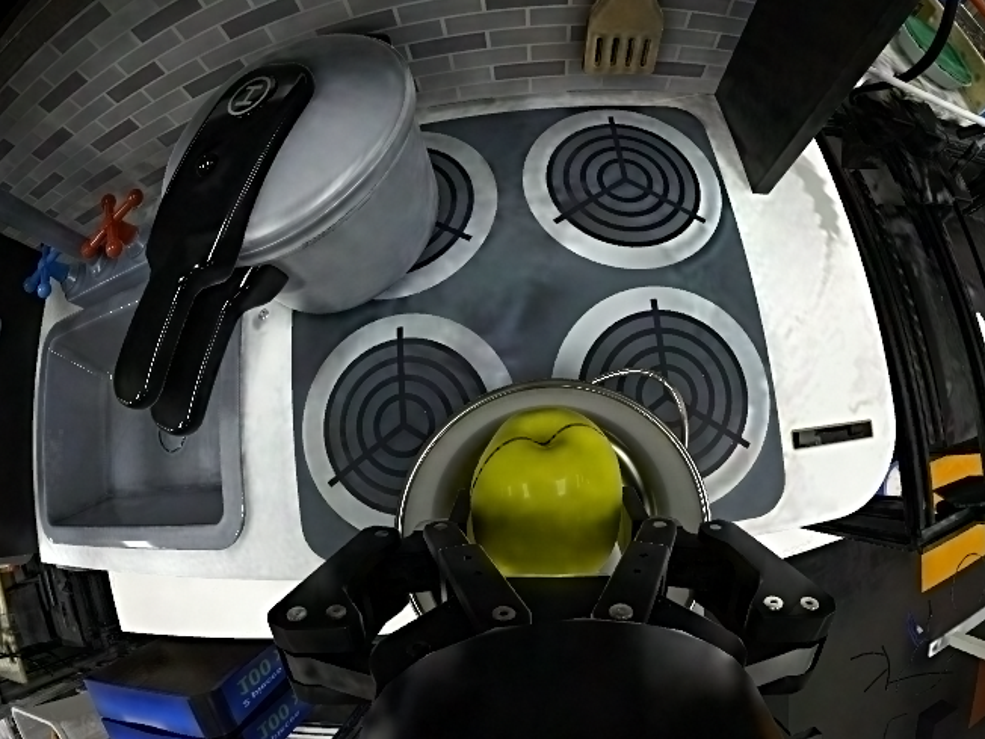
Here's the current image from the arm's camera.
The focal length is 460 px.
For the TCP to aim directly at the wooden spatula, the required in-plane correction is five centimetres to the right and twenty-five centimetres up.
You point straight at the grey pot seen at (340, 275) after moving nine centimetres to the left and ten centimetres up.
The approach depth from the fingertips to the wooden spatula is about three centimetres.
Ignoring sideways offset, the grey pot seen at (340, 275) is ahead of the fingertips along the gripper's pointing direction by two centimetres.
